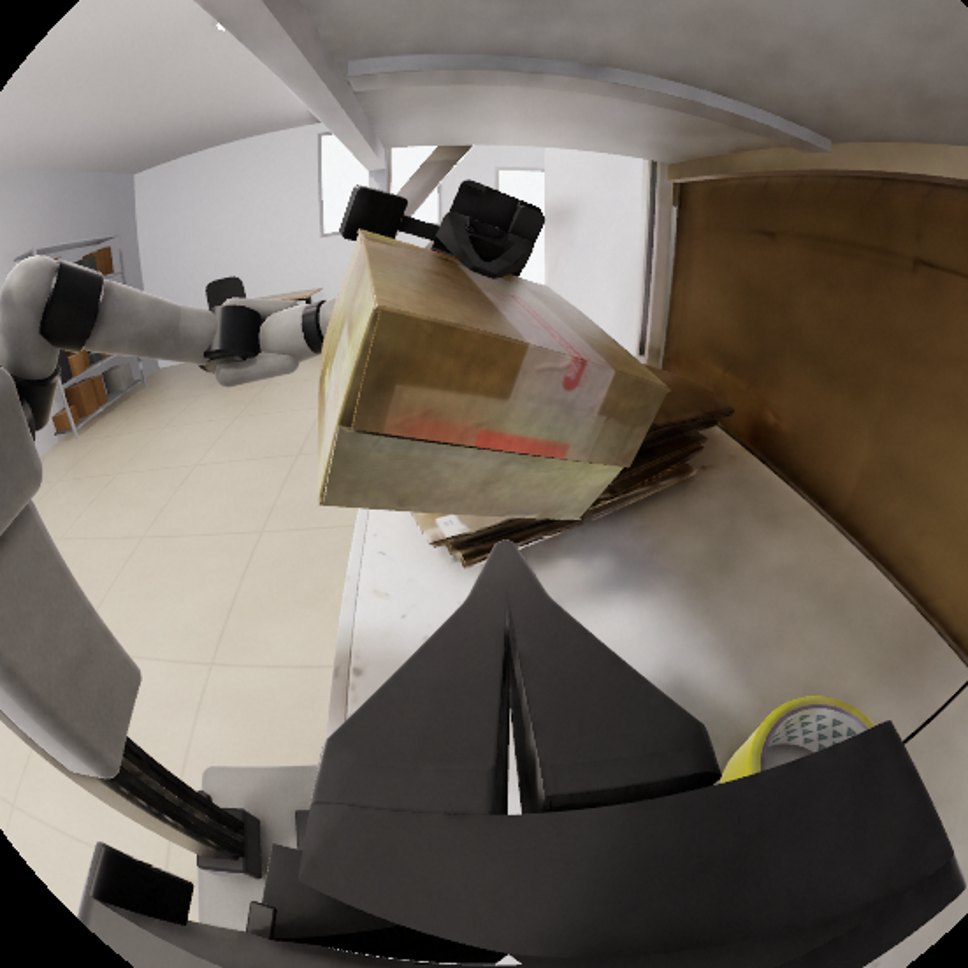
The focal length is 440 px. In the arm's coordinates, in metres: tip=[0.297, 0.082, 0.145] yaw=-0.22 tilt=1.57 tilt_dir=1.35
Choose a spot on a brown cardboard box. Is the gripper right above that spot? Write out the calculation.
Brown cardboard box: pixel (508, 389)
Where the gripper would land: (510, 782)
Offset right in the picture ≈ 0.002 m
Offset up in the picture ≈ 0.069 m
Picture right, in the arm's axes = (cos(yaw), sin(yaw)) = (cos(-0.22), sin(-0.22)) = (0.976, -0.218)
Picture up, in the arm's axes = (-sin(yaw), cos(yaw)) = (0.218, 0.976)
Move = offset right * picture right + offset up * picture up = 0.002 * (0.976, -0.218) + 0.069 * (0.218, 0.976) = (0.017, 0.067) m
Target = tip + move = (0.297, 0.082) + (0.017, 0.067) = (0.314, 0.149) m
Length of the move = sqrt(0.017^2 + 0.067^2) = 0.069 m
Lined up (within 0.02 m)? 0.069 >= 0.02, so no
